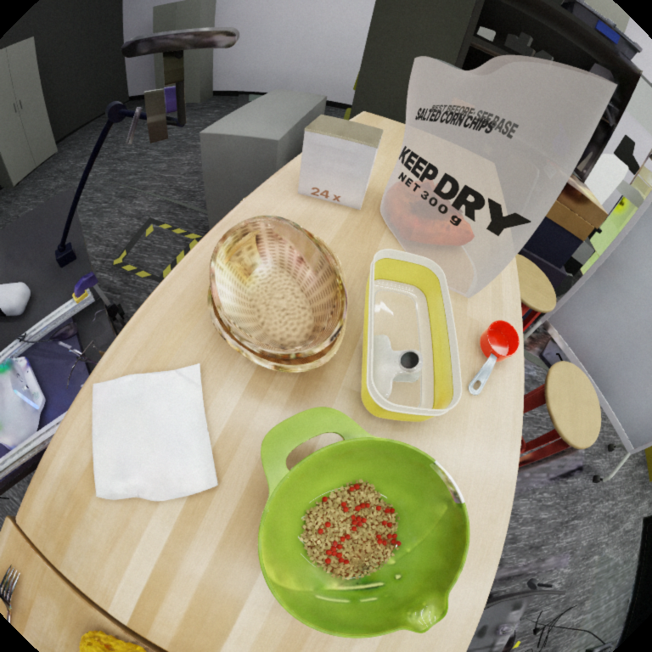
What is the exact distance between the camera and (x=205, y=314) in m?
0.392

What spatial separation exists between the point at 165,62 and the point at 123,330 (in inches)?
15.64

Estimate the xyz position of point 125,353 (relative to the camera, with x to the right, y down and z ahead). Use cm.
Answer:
(-27.0, 3.7, 33.9)

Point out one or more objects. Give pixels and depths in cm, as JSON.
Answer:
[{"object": "lentils", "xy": [356, 538], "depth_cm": 25.4}, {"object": "white napkin", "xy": [131, 415], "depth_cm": 29.5}, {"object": "green bowl", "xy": [421, 485], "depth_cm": 26.9}, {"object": "stool", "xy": [569, 380], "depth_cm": 82.7}, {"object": "brown wicker basket", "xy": [306, 295], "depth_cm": 40.4}, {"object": "white box", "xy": [342, 170], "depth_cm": 51.4}]

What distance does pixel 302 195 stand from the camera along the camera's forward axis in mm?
580

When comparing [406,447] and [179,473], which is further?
[179,473]

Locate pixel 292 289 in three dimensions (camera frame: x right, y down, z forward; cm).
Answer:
(-4.6, -5.1, 40.8)

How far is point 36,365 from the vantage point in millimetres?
447

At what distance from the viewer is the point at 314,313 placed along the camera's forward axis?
389 mm

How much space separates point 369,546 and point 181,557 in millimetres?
202

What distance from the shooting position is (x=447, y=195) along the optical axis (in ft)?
1.336

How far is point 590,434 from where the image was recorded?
71.5 cm

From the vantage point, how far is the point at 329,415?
10.26 inches

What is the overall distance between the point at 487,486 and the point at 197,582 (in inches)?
14.43

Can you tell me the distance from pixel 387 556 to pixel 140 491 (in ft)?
0.911

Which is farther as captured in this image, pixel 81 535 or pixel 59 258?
pixel 59 258

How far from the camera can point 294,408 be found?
34.2 centimetres

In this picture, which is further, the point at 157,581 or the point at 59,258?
the point at 59,258
